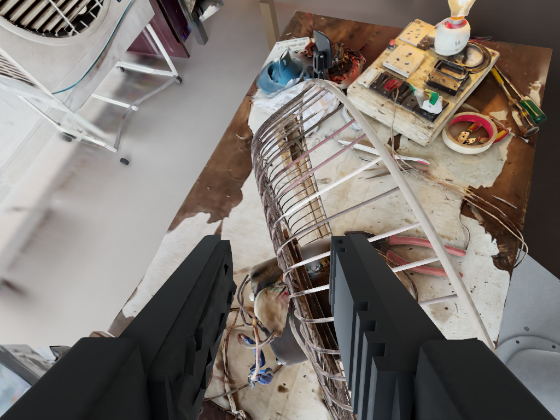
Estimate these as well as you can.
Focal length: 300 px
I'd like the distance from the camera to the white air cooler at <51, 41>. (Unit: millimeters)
1129 millimeters

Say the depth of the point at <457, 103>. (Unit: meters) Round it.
0.61 meters

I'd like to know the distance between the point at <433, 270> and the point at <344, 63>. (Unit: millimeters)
493 millimeters

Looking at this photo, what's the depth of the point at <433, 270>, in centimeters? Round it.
52 centimeters

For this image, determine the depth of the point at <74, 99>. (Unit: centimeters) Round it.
128 centimeters

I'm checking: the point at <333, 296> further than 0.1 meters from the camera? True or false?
false

